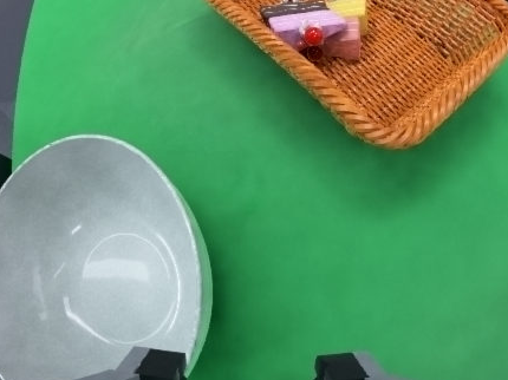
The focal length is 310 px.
<question>alignment move for the orange wicker basket @ (371,109) (centimeters)?</question>
<answer>11.1 centimetres to the right, then 12.8 centimetres up</answer>
<question>Under 10 centimetres from my fingertips to the pink brown cake @ (290,26)?</question>
<answer>no</answer>
<question>What's the end-effector-frame vertical offset between the gripper's line and the point at (187,112) (centimeters)?</question>
<answer>13.4 centimetres up</answer>
<question>Still short of the orange wicker basket @ (371,109) after the jaws advance 10 centimetres straight ahead?</question>
<answer>yes</answer>
